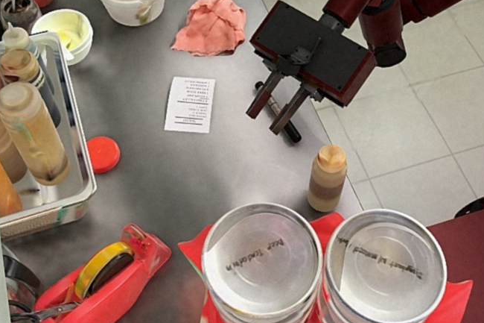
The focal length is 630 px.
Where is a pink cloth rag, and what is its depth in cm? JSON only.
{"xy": [223, 31], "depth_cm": 121.3}
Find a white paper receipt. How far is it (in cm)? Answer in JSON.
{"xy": [191, 107], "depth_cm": 113.4}
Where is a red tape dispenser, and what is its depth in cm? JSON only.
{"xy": [118, 265], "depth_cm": 87.8}
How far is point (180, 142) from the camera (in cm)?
110.4
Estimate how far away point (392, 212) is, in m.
0.776
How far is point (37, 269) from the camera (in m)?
0.966
